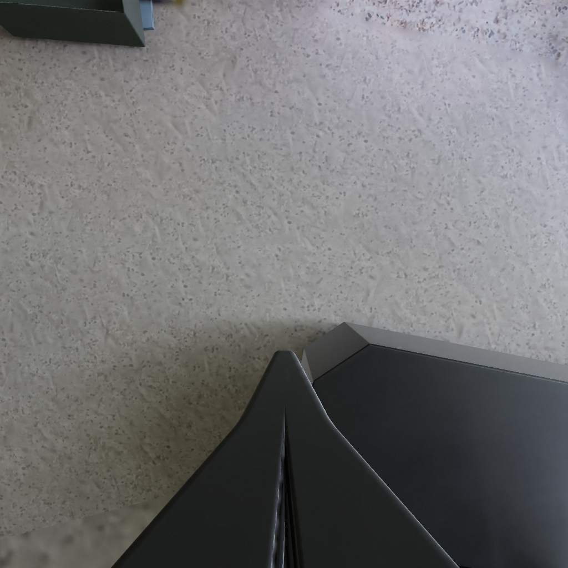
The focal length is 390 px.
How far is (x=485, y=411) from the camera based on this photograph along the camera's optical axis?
19.51 inches

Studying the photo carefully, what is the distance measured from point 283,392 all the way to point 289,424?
0.035 feet

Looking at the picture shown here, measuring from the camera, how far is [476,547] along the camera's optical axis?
50.2 cm

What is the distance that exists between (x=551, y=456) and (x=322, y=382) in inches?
12.28

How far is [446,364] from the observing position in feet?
1.618

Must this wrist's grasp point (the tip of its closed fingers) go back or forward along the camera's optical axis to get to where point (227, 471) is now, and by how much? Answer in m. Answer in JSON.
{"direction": "back", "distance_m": 0.049}

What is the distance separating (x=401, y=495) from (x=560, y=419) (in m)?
0.227

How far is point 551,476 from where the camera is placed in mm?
499

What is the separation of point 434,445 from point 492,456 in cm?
7.7

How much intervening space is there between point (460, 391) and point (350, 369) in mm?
144

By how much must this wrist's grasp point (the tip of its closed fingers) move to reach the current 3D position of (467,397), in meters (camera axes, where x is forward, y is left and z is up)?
(0.396, -0.235, -0.125)

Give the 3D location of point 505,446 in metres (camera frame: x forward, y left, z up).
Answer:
(0.497, -0.285, -0.210)

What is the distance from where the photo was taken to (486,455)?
0.498 m

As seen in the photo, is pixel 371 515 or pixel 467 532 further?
pixel 467 532

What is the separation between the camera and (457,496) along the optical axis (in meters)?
0.500

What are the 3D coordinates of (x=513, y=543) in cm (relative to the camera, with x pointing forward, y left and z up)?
(50.2, -29.9, -33.8)

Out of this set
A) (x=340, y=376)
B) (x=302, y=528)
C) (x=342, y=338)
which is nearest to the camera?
(x=302, y=528)

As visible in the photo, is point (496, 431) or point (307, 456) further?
point (496, 431)

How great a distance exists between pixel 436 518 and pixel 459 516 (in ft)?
0.095

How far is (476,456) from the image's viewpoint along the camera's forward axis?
0.498 metres

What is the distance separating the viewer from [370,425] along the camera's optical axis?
0.496m

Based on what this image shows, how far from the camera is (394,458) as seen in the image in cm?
49.7

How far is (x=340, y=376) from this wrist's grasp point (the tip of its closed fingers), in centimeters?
41.2

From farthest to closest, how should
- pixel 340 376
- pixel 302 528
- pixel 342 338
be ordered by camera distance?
pixel 342 338 → pixel 340 376 → pixel 302 528

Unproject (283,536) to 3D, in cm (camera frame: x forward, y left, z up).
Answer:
(7.5, 0.0, -4.9)

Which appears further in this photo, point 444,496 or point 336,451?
point 444,496
